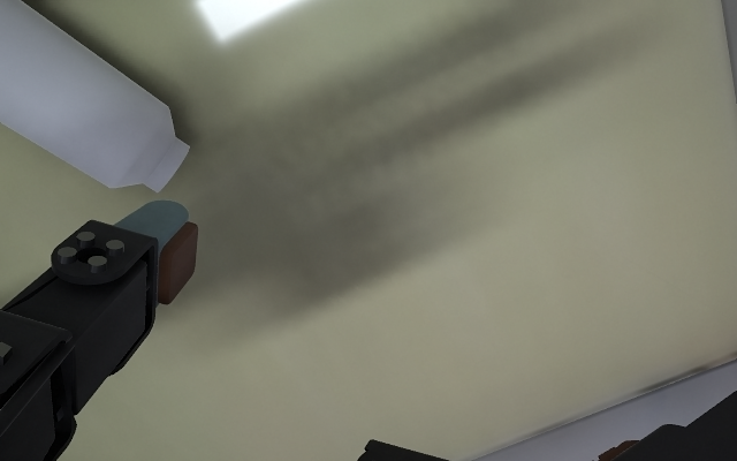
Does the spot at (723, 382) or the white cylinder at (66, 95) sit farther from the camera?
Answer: the spot at (723, 382)
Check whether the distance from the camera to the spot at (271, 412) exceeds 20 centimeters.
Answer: yep
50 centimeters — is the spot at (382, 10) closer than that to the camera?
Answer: yep
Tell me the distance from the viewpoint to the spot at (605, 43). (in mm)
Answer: approx. 278 millimeters
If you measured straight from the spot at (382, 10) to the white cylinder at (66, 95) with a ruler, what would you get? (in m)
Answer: approx. 0.138 meters
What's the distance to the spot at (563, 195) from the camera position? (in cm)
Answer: approx. 31.6 centimeters
